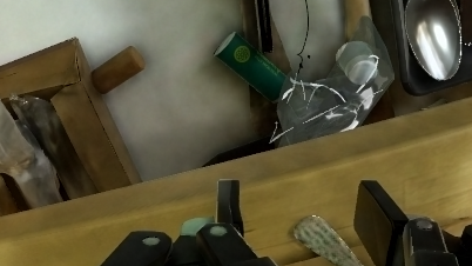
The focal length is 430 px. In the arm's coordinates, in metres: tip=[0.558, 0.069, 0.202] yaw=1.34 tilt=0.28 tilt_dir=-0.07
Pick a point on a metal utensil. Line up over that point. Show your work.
Metal utensil: pixel (316, 237)
Where the gripper would land: (241, 19)
Error right in the image ≈ 0.026 m
Error up in the image ≈ -0.055 m
Image right, in the arm's axes = (cos(yaw), sin(yaw)) = (cos(1.34), sin(1.34)) = (0.229, 0.973)
Image up, in the arm's axes = (-sin(yaw), cos(yaw)) = (-0.973, 0.229)
Move = error right * image right + error up * image up = 0.026 * (0.229, 0.973) + (-0.055) * (-0.973, 0.229) = (0.059, 0.013) m
Target = tip + move = (0.558, 0.069) + (0.059, 0.013) = (0.617, 0.082) m
Length of the move = sqrt(0.059^2 + 0.013^2) = 0.060 m
Lined up before the move (within 0.02 m)? 0.060 >= 0.02, so no
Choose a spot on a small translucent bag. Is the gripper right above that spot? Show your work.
Small translucent bag: pixel (22, 163)
Where the gripper would land: (241, 19)
Error right in the image ≈ -0.196 m
Error up in the image ≈ -0.113 m
Image right, in the arm's axes = (cos(yaw), sin(yaw)) = (cos(1.34), sin(1.34)) = (0.229, 0.973)
Image up, in the arm's axes = (-sin(yaw), cos(yaw)) = (-0.973, 0.229)
Move = error right * image right + error up * image up = -0.196 * (0.229, 0.973) + (-0.113) * (-0.973, 0.229) = (0.065, -0.217) m
Target = tip + move = (0.558, 0.069) + (0.065, -0.217) = (0.623, -0.148) m
Length of the move = sqrt(0.065^2 + (-0.217)^2) = 0.227 m
Lined up (within 0.02 m)? 0.227 >= 0.02, so no
